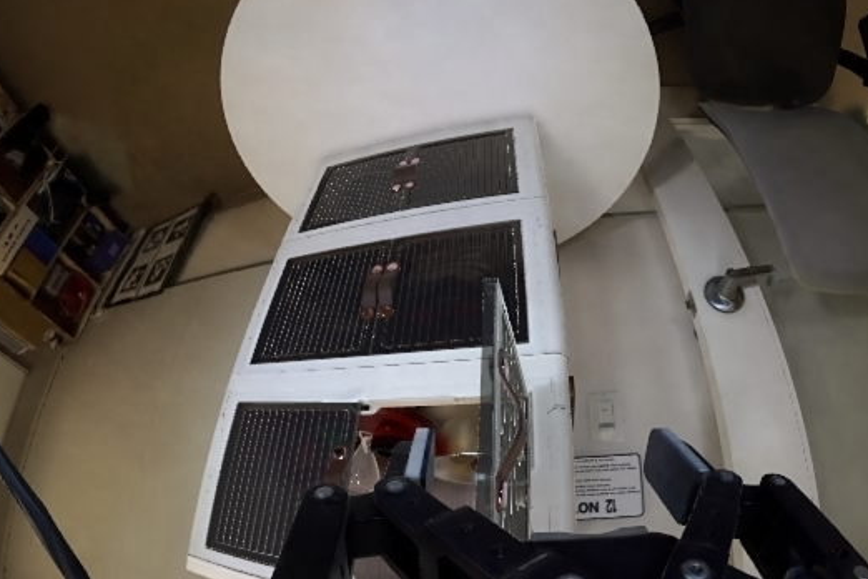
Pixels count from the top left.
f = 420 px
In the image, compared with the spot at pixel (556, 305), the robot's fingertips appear lower.
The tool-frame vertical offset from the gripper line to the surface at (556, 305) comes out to 0.4 inches up.
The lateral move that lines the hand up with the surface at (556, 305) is 3.3 inches to the right.
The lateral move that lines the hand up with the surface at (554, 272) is 3.5 inches to the right.
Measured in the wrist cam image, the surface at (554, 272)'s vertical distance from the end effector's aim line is 1.9 inches up.
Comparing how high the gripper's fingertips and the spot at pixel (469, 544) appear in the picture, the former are higher.
